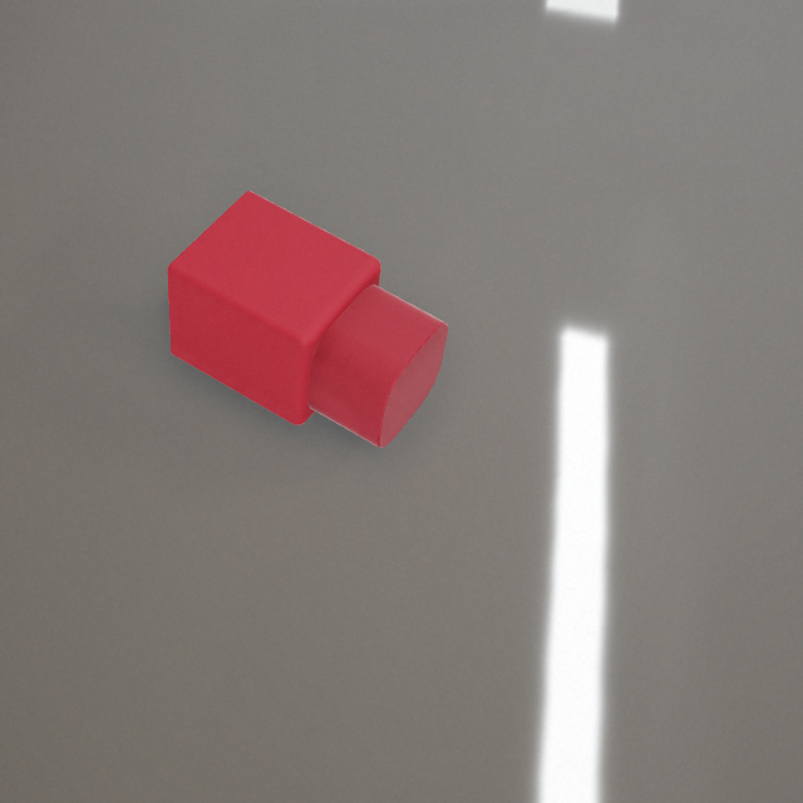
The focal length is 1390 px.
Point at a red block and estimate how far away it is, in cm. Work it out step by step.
Position in the image: (279, 277)
Edges: (182, 252), (427, 395)
Apparent size = sqrt((427 - 182)^2 + (395 - 252)^2) = 284 px
True size ≈ 6.5 cm
Distance from the camera = focal length * true size / apparent size = 1390 * 6.5 / 284 = 31.8 cm
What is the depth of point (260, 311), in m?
0.304
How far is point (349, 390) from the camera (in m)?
0.306
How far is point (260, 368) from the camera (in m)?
0.316
